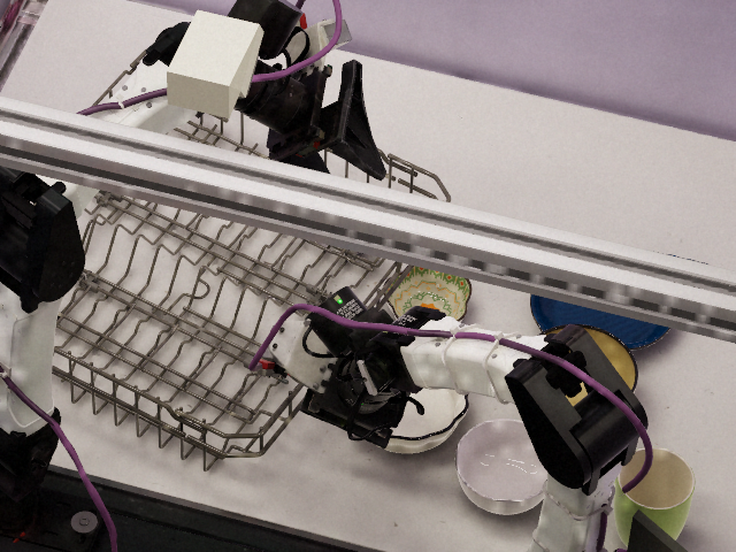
distance the grey wire dish rack located at column 139, row 413 to the spot at column 122, row 29 (feet): 2.1
distance from the spot at column 414, row 346 to the spot at column 362, row 39 (feet): 2.7
the grey wire dish rack located at column 139, row 413 range from camera (feet): 10.6
camera-to-spot at column 712, row 352 distance (feet): 11.1
the spot at column 122, row 29-the spot at column 414, row 346 closer to camera: spot at column 414, row 346
the spot at column 39, row 254 compared to the spot at column 362, row 39, nearer: spot at column 39, row 254
the spot at column 490, row 47 depth estimate (feet): 11.9
